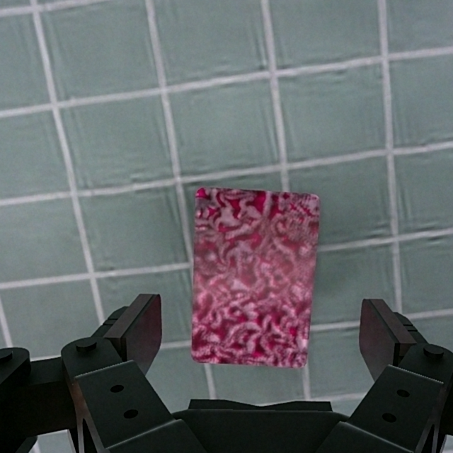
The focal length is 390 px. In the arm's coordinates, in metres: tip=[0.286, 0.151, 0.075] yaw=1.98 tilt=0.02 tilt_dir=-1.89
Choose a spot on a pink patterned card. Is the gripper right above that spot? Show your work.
Pink patterned card: at (270, 267)
Spot straight below the gripper: (263, 287)
Gap right in the image: about 0.003 m
Gap up in the image: about 0.010 m
Image right, in the arm's axes = (cos(yaw), sin(yaw)) = (cos(1.98), sin(1.98)) = (-0.398, 0.917)
Image up, in the arm's axes = (-sin(yaw), cos(yaw)) = (-0.917, -0.398)
Move = gap right * image right + gap up * image up = 0.003 * (-0.398, 0.917) + 0.010 * (-0.917, -0.398) = (-0.010, -0.001) m
Goal = tip + move = (0.286, 0.151) + (-0.010, -0.001) = (0.276, 0.150) m
Length of the move = sqrt((-0.010)^2 + (-0.001)^2) = 0.010 m
Lined up (within 0.02 m)? 0.010 < 0.02, so yes
